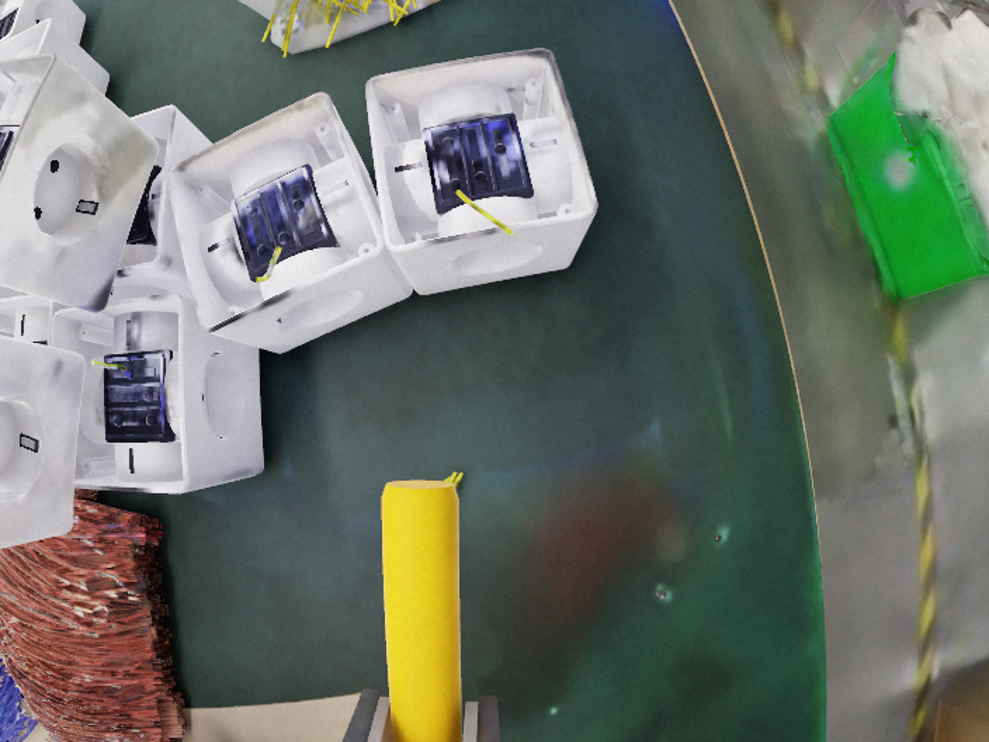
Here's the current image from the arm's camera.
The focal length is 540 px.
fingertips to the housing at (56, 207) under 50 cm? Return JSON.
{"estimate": true}
